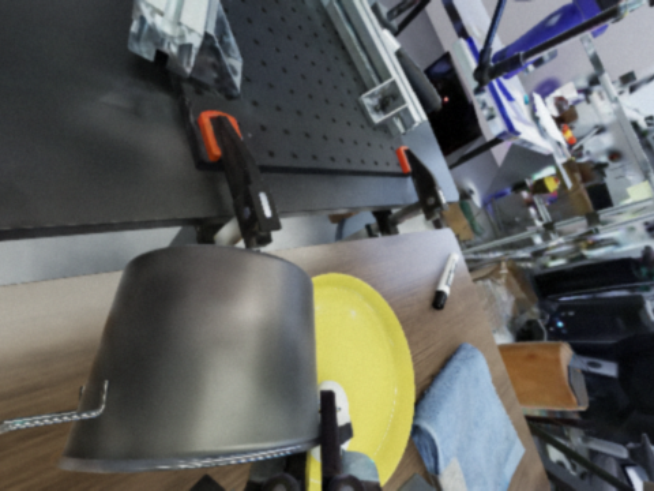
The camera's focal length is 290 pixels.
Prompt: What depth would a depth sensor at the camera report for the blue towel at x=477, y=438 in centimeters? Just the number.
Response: 34.5

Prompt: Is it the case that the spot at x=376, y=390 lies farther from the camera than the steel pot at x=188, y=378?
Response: Yes.

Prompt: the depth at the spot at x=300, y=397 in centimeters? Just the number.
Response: 10.2

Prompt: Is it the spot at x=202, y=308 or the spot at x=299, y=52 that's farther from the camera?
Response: spot at x=299, y=52

